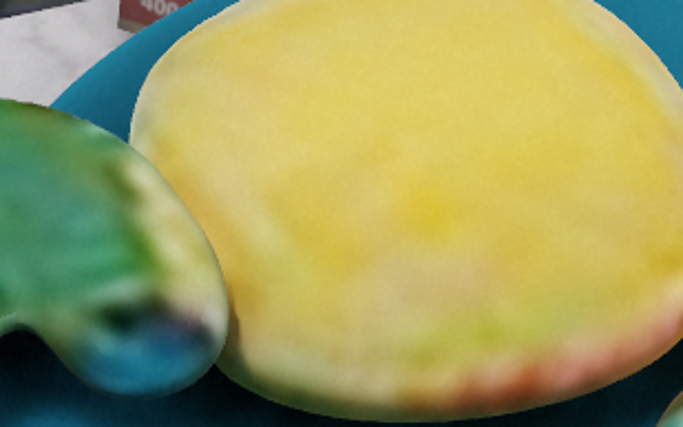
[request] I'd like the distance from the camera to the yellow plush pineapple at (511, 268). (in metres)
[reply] 0.156 m.
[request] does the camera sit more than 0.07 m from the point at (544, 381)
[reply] Yes.
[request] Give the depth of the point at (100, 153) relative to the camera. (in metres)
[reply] 0.158 m.
